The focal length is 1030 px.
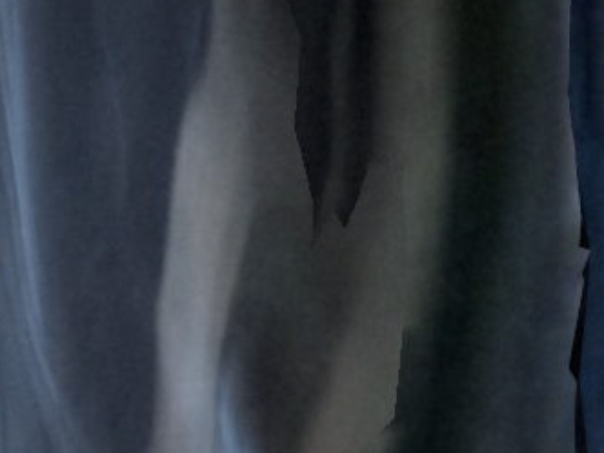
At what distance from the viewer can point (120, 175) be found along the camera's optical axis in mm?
154

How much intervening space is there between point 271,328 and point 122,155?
5.3 cm

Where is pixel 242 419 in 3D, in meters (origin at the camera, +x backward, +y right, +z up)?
(-0.112, -0.006, -0.021)

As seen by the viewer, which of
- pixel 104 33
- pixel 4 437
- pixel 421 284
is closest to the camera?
pixel 421 284

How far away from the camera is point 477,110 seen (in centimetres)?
10.3

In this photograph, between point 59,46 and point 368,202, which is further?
point 59,46

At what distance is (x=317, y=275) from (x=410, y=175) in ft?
0.05

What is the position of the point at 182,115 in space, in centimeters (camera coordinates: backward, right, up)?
(-13.1, -1.5, 1.4)

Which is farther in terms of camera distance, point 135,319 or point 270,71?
point 135,319

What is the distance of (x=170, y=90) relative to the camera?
0.442 feet

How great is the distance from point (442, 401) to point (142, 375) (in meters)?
0.07

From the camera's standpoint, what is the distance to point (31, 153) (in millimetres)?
193

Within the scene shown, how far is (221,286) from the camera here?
12.1 centimetres

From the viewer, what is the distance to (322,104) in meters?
0.11

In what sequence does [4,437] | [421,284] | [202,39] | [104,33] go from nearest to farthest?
[421,284] < [202,39] < [104,33] < [4,437]

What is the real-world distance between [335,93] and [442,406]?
34 millimetres

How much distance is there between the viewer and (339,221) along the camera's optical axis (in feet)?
0.35

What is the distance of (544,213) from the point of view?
0.350 feet

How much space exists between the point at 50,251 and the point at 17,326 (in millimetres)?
46

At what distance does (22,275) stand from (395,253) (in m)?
0.13

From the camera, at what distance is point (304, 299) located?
4.23 inches

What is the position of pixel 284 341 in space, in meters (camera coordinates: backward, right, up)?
(-0.108, -0.002, -0.012)

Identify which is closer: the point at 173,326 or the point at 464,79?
the point at 464,79
